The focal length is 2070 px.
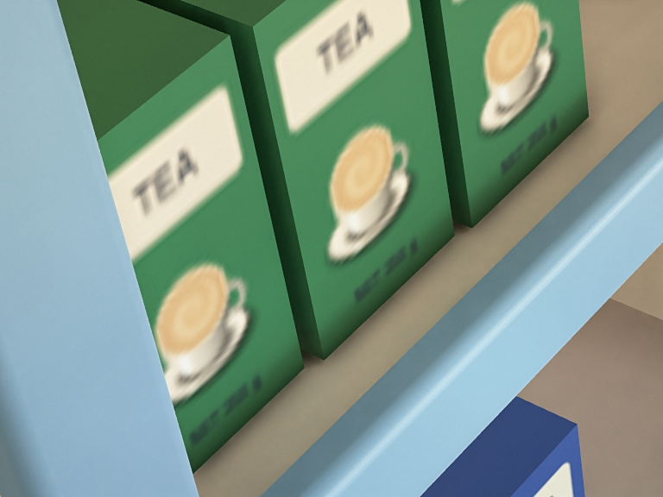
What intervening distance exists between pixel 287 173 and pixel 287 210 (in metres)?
0.02

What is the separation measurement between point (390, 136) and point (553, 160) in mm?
123

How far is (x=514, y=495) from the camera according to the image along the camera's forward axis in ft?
3.44

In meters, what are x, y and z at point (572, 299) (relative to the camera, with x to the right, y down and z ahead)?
(0.104, 0.022, 0.892)

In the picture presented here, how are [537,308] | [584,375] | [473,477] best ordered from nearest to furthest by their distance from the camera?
1. [537,308]
2. [473,477]
3. [584,375]

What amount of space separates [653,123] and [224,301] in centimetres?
23.4

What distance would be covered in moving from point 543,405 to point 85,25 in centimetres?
62.5

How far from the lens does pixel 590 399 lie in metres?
1.32

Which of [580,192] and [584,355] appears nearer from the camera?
[580,192]

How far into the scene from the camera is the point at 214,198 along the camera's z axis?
0.78 m

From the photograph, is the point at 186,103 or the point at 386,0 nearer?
the point at 186,103

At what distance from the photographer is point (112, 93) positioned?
74.0 cm

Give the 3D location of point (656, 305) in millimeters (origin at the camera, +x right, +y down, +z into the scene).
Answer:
(214, 37, 1364)

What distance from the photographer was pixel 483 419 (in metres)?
0.87

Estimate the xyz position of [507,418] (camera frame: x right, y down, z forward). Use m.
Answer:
(0.092, 0.089, 1.086)

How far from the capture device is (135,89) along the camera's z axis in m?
0.74

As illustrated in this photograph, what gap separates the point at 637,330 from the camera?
4.477 ft

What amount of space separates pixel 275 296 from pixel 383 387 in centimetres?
5.7

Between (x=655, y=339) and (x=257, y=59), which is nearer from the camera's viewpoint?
(x=257, y=59)

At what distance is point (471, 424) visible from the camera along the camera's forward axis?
86.0 cm

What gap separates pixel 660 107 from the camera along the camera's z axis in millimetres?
935

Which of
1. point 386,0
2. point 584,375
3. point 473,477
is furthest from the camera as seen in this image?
point 584,375

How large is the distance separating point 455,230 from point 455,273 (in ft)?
0.09
